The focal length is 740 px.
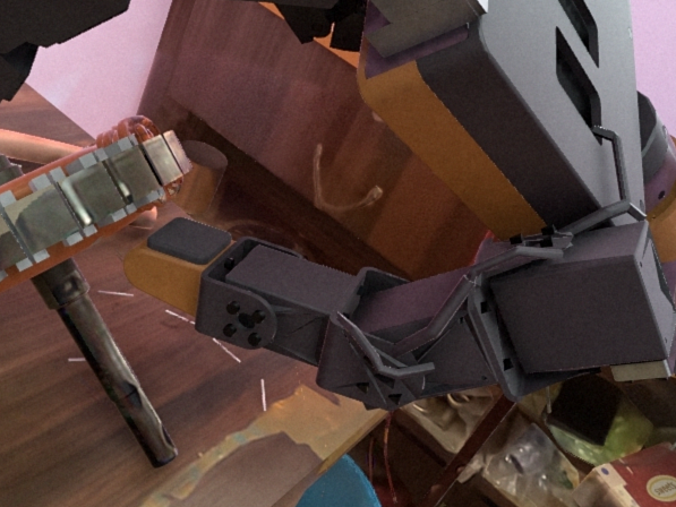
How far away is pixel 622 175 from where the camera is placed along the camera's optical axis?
0.207 metres

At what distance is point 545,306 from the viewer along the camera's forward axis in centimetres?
20.0

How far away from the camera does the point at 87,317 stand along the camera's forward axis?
0.856ft

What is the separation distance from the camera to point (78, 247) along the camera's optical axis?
23.0 centimetres

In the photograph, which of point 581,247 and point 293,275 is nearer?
point 581,247

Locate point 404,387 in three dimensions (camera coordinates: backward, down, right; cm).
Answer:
(-21.4, 3.9, 1.9)

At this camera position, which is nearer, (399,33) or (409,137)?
(399,33)

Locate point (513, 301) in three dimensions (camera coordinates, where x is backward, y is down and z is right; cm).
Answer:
(-20.4, 1.3, 4.8)

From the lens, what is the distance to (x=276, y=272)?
23.4 cm

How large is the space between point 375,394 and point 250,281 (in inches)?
2.00

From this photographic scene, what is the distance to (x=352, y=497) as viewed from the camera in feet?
3.311

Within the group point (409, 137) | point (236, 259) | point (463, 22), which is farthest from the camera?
point (236, 259)

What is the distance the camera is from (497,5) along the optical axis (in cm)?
17.1

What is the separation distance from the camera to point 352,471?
1.010 meters

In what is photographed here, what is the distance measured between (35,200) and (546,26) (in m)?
0.146

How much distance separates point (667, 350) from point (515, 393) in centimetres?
4.2

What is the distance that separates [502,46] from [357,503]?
0.919 meters

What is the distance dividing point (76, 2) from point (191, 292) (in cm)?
9.5

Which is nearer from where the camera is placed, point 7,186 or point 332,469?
point 7,186

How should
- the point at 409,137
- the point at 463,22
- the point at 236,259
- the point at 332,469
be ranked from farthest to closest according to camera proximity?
1. the point at 332,469
2. the point at 236,259
3. the point at 409,137
4. the point at 463,22

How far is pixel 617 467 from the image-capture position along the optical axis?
2.857ft

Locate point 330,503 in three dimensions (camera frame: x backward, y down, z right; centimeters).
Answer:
(-104.0, 35.4, -1.1)

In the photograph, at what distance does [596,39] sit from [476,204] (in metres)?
0.076
